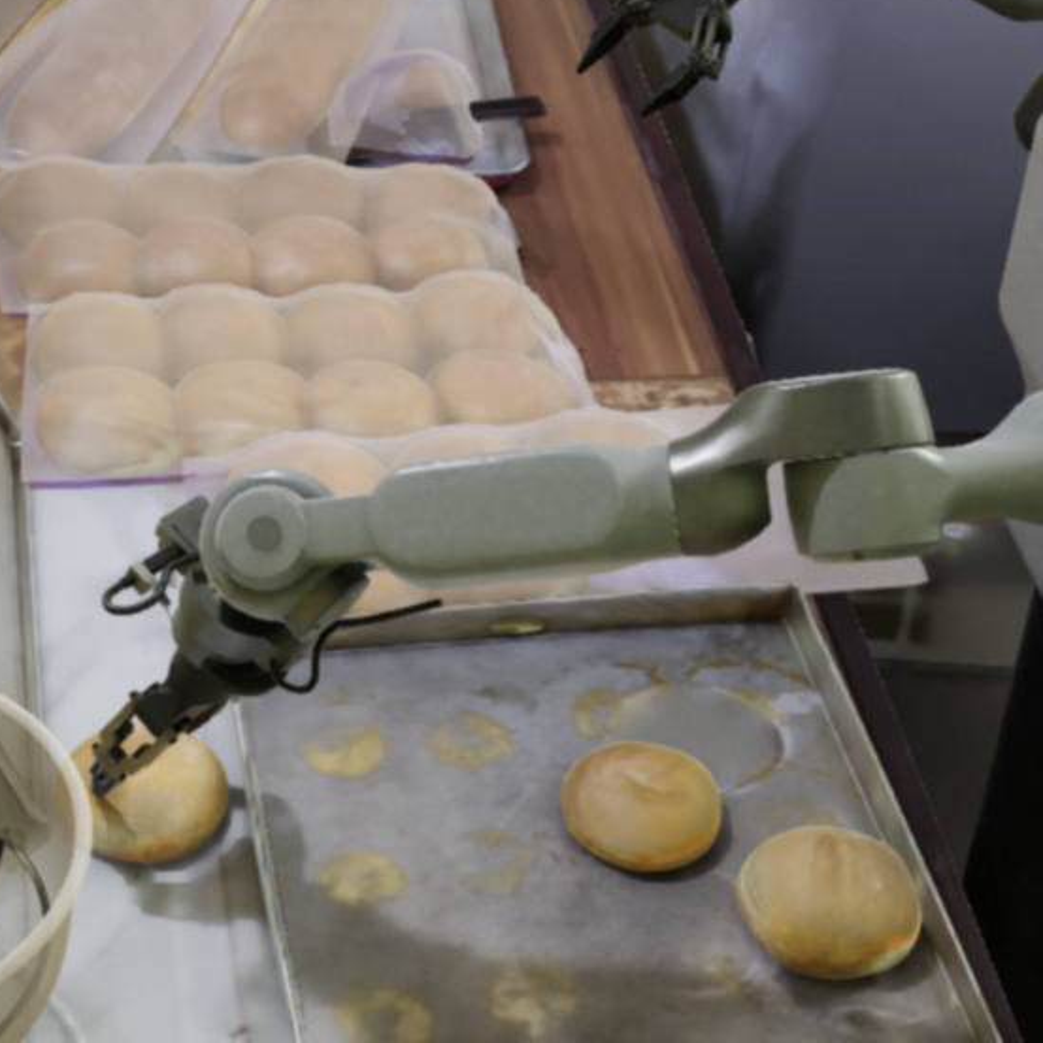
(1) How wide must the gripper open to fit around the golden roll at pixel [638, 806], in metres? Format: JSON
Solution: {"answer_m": 0.11}
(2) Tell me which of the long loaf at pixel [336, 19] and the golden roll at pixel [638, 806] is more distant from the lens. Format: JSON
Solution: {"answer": "long loaf"}
